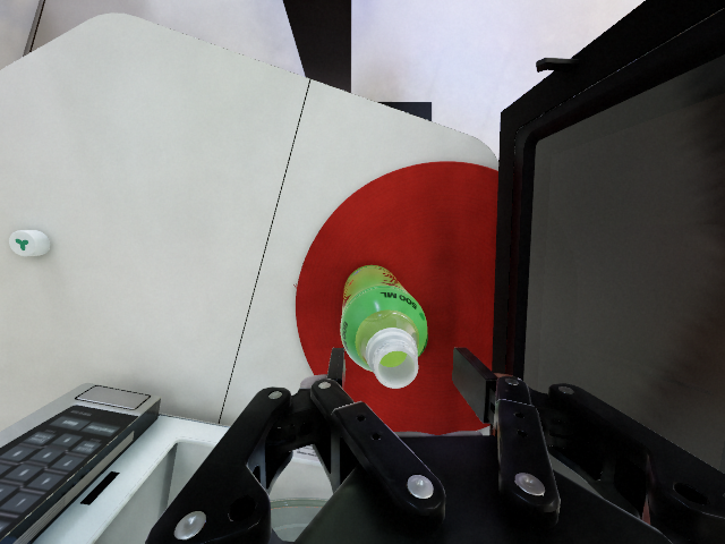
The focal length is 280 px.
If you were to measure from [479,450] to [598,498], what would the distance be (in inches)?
1.07

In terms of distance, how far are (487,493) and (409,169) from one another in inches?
12.69

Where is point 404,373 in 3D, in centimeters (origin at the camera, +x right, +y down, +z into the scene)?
(2.5, 6.1, 16.7)

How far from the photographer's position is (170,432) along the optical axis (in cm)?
32.8

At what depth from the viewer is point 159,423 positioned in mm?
336

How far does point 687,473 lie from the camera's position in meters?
0.07

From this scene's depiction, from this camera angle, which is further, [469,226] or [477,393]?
[469,226]

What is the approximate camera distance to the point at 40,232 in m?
0.33

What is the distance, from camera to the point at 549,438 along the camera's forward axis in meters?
0.11

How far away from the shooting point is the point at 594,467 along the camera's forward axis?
0.10 metres

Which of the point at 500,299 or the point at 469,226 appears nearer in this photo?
the point at 500,299

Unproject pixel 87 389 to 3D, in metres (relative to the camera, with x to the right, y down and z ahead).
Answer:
(-0.315, 0.134, 0.321)

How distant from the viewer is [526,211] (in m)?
0.28

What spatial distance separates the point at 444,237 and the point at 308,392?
281mm

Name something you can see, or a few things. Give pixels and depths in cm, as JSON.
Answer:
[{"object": "green bottle", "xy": [386, 315], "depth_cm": 19.0}]

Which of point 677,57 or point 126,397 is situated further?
point 126,397

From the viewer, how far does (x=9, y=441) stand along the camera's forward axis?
0.802 feet
